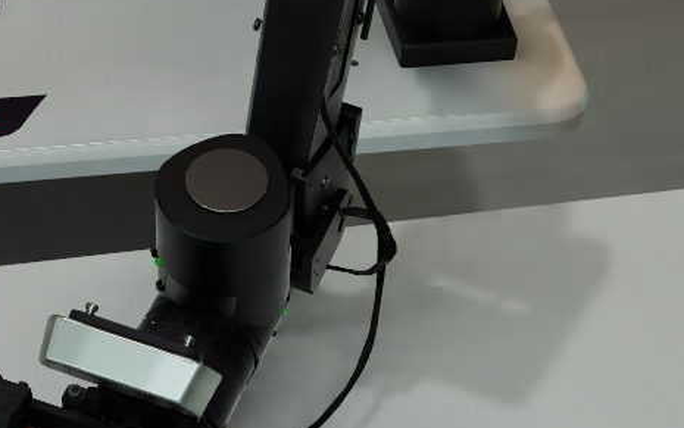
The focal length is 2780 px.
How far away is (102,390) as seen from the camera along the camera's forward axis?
1.239 metres

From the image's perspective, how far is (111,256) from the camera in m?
1.435

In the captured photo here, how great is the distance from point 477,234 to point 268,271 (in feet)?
0.804

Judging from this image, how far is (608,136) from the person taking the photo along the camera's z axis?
2.749 m

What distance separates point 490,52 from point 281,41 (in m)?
0.319

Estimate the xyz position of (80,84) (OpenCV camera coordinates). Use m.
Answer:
(-0.144, -0.071, 1.530)

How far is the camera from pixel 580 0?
2918 mm

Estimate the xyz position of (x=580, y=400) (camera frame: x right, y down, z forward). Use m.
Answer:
(0.119, 0.093, 1.385)

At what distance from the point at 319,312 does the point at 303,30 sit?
0.670 ft

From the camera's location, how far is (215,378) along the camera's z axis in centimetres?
117.8

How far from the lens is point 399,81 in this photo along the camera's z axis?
5.103 ft

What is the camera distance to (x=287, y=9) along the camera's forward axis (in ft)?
4.133

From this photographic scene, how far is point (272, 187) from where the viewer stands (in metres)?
1.243

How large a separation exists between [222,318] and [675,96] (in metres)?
1.594

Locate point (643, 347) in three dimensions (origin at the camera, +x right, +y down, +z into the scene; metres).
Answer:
(0.154, 0.068, 1.418)

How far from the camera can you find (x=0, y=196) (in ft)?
5.535
